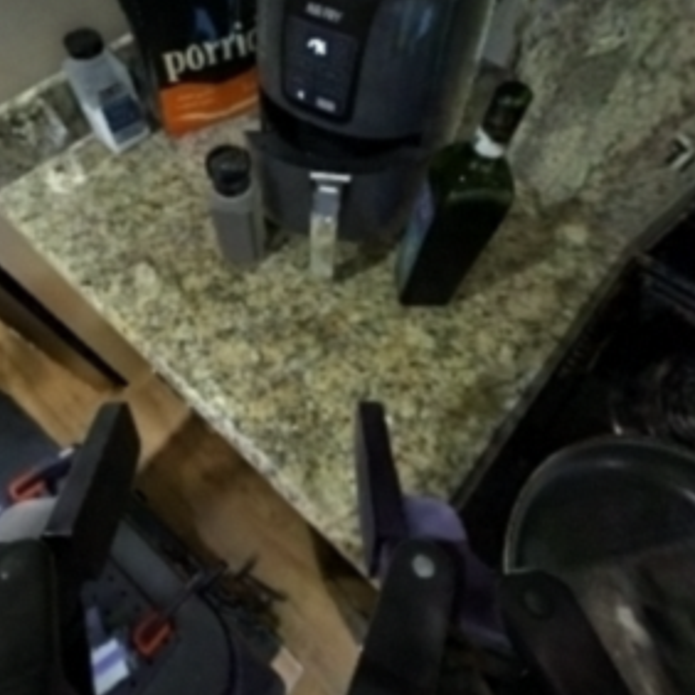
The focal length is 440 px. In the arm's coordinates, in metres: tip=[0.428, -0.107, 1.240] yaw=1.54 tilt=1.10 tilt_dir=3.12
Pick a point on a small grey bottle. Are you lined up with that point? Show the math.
Small grey bottle: pixel (245, 218)
Where the gripper would land if lowered vertically: (294, 525)
Gap right in the picture: about -0.053 m
Gap up in the picture: about 0.323 m
Picture right, in the arm's axes = (cos(yaw), sin(yaw)) = (cos(1.54), sin(1.54)) = (0.031, 1.000)
Picture up, in the arm's axes = (-sin(yaw), cos(yaw)) = (-1.000, 0.031)
Move = gap right * picture right + gap up * picture up = -0.053 * (0.031, 1.000) + 0.323 * (-1.000, 0.031) = (-0.325, -0.043) m
Goal = tip + move = (0.428, -0.107) + (-0.325, -0.043) = (0.103, -0.150) m
Length of the move = sqrt((-0.325)^2 + (-0.043)^2) = 0.328 m
Lined up (within 0.02 m)? 0.328 >= 0.02, so no
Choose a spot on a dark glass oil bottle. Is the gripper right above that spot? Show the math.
Dark glass oil bottle: pixel (432, 267)
Where the gripper would land if lowered vertically: (294, 525)
Gap right in the picture: about 0.172 m
Gap up in the picture: about 0.249 m
Picture right, in the arm's axes = (cos(yaw), sin(yaw)) = (cos(1.54), sin(1.54)) = (0.031, 1.000)
Picture up, in the arm's axes = (-sin(yaw), cos(yaw)) = (-1.000, 0.031)
Move = gap right * picture right + gap up * picture up = 0.172 * (0.031, 1.000) + 0.249 * (-1.000, 0.031) = (-0.244, 0.180) m
Goal = tip + move = (0.428, -0.107) + (-0.244, 0.180) = (0.184, 0.073) m
Length of the move = sqrt((-0.244)^2 + 0.180^2) = 0.303 m
Lined up (within 0.02 m)? 0.303 >= 0.02, so no
